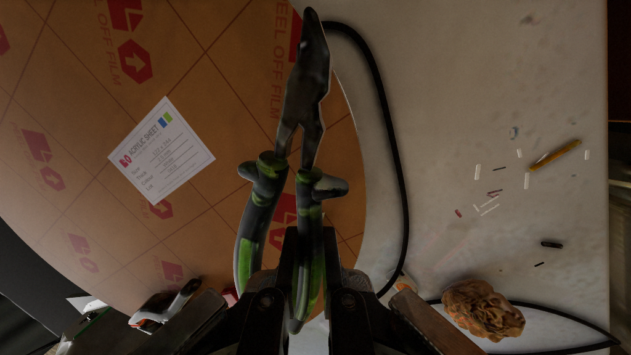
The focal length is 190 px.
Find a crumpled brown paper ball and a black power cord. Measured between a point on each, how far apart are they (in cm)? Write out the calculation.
Crumpled brown paper ball: at (477, 305), depth ≈ 23.2 cm
Black power cord: at (393, 140), depth ≈ 21.2 cm
Gap in the image plane ≈ 22.2 cm
Depth gap = 23.2 − 21.2 = 2.0 cm
Distance = √(gap in the image plane² + depth gap²) = √(22.2² + 2.0²) = 22.3 cm
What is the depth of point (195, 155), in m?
0.177
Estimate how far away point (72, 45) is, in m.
0.157
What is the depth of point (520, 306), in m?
0.268
